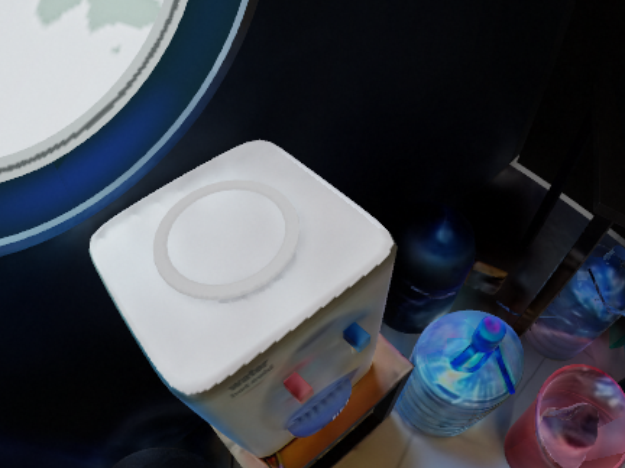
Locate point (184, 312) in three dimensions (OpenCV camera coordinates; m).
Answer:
(-0.140, 0.083, 0.412)

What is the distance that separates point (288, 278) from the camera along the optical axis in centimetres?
43.5

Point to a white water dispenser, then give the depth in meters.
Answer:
[284, 253], 0.452 meters

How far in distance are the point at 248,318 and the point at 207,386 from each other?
8.3cm

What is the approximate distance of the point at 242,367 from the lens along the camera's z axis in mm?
376

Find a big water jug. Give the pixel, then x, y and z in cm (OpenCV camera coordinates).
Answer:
(436, 399), at (28.2, 38.0, 83.1)

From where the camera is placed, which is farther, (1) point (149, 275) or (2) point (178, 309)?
(1) point (149, 275)

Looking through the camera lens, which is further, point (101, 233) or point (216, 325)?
point (101, 233)

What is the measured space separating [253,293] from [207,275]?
6.2 cm

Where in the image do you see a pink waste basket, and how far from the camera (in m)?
(576, 441), 0.794 m

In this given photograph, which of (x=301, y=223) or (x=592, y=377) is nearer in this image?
(x=301, y=223)

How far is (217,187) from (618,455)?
1.111 metres

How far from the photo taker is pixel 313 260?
1.470ft

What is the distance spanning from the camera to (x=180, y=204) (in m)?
0.511

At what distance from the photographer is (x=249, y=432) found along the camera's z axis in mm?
504

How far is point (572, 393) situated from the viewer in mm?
910

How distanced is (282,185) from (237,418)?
30.3cm

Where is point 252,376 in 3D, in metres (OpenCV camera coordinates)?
(-0.065, 0.147, 0.395)

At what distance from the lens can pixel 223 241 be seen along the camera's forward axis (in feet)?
1.546

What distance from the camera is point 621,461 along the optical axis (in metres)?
0.659
